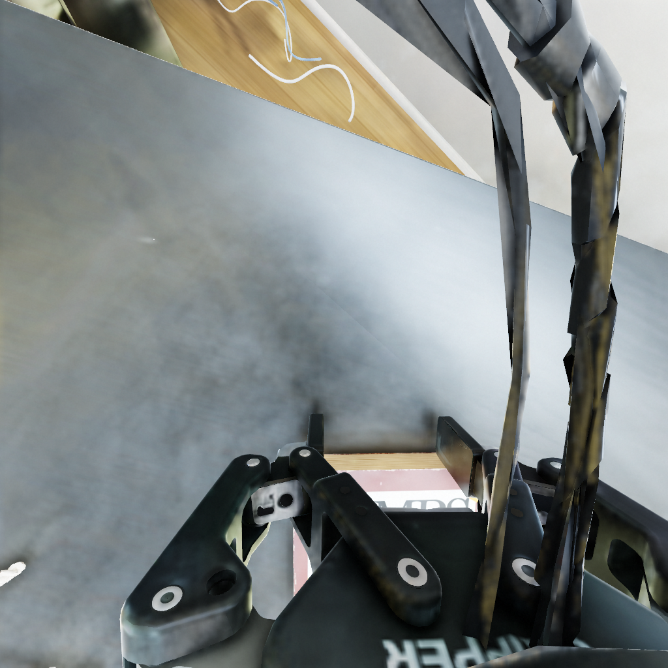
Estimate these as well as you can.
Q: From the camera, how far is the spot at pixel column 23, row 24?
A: ~128 mm
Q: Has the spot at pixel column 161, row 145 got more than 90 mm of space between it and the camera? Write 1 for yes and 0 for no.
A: 1
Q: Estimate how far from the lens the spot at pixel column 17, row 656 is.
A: ~177 mm
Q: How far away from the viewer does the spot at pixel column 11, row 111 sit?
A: ~133 mm
